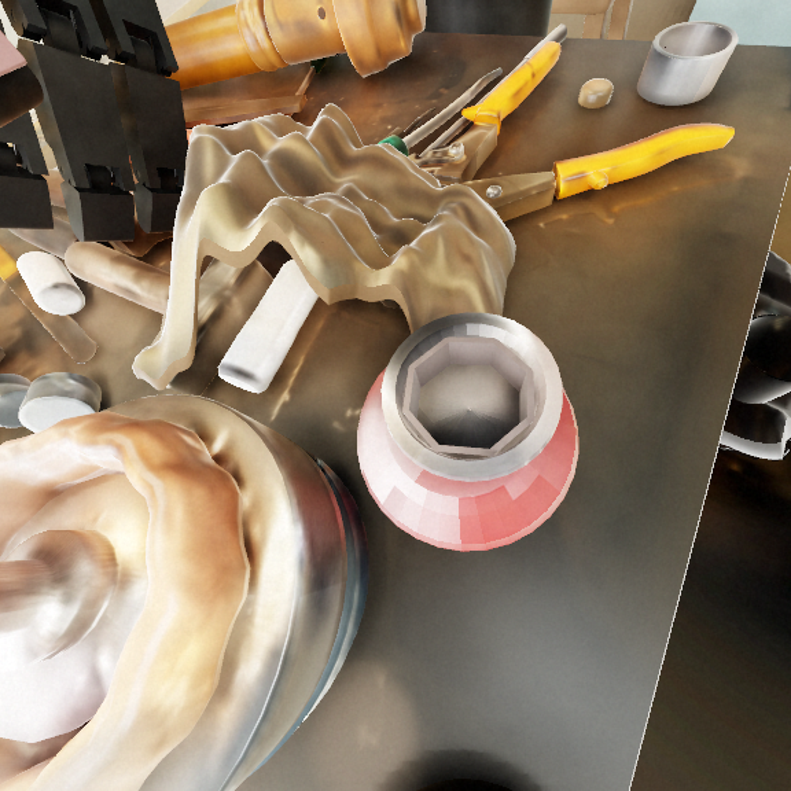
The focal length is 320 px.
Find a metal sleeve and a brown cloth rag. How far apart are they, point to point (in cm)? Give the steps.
Metal sleeve: at (692, 62), depth ≈ 20.5 cm
Brown cloth rag: at (404, 221), depth ≈ 17.6 cm
Gap in the image plane ≈ 21.5 cm
Depth gap = 20.5 - 17.6 = 2.9 cm
Total distance = √(gap in the image plane² + depth gap²) = √(21.5² + 2.9²) = 21.7 cm
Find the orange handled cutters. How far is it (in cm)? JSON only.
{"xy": [457, 168], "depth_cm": 21.2}
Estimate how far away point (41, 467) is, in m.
0.085
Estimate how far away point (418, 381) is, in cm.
7.9
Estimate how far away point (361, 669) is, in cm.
12.7
